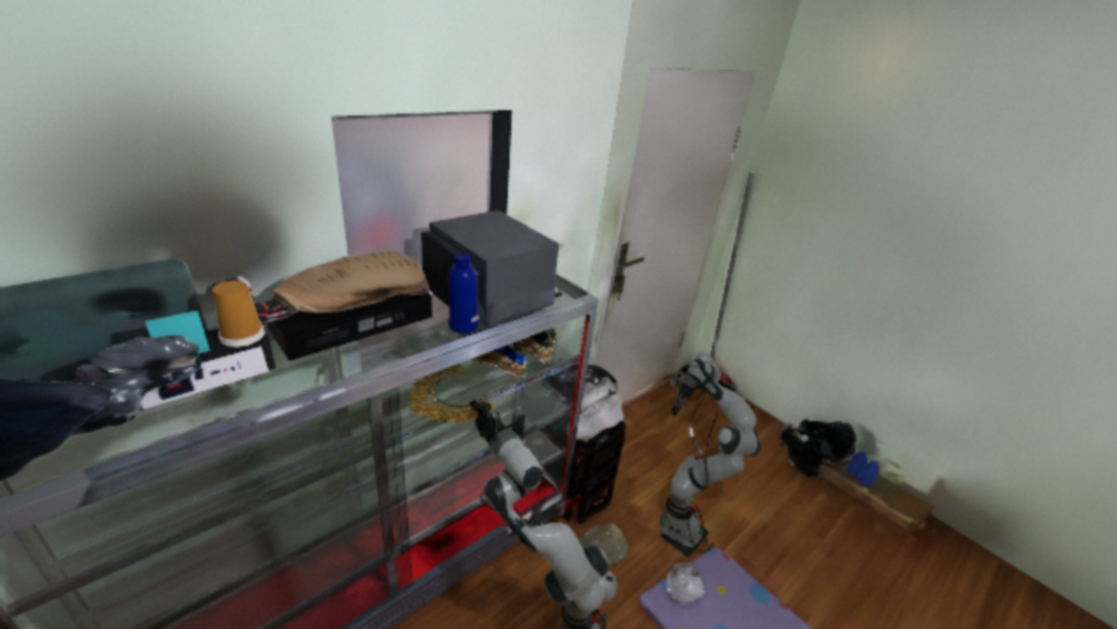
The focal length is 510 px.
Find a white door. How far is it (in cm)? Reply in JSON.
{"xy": [702, 140], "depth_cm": 264.4}
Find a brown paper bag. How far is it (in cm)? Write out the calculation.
Pixel: (353, 276)
Opposite edges: (343, 256), (353, 307)
Apparent size = √((353 − 343)² + (307 − 256)²) = 52 px
True size ≈ 15.2 cm
Depth = focal length × true size ÷ apparent size = 510 × 15.2 ÷ 52 = 149.1 cm
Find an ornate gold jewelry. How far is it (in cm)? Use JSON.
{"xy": [431, 413], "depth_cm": 164.4}
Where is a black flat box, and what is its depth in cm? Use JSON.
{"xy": [391, 311], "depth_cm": 155.7}
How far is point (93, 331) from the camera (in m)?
1.20
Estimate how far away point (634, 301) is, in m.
2.91
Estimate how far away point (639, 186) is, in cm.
246.7
